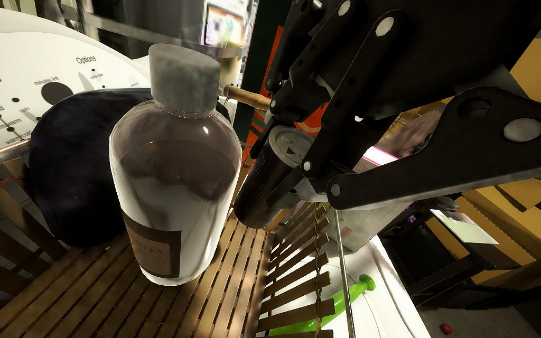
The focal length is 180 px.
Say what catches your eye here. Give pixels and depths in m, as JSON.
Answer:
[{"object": "flat rectangular slab", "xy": [466, 232], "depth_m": 0.925}, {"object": "black furniture", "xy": [477, 256], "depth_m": 0.818}]

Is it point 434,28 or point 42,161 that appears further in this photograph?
point 42,161

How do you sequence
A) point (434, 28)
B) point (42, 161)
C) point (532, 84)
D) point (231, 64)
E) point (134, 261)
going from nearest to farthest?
point (434, 28) < point (42, 161) < point (134, 261) < point (231, 64) < point (532, 84)

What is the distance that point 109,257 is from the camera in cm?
16.8

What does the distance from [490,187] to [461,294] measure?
70.2 cm

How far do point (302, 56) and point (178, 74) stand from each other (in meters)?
0.061

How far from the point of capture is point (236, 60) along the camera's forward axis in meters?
0.779

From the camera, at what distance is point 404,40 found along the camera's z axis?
0.061m

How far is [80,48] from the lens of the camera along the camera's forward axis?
23.1 cm

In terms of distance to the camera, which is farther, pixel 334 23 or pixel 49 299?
pixel 49 299

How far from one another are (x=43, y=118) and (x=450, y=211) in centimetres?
157.5

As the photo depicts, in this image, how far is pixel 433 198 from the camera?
1.086 m

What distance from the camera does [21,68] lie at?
0.176 meters

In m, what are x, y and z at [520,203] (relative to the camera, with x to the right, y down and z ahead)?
(1.374, 0.190, 0.996)

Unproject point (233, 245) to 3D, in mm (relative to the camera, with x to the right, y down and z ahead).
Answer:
(-44, 90, 213)

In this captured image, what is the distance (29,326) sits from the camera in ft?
0.412

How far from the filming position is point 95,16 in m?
0.554

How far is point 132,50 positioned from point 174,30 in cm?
21.7
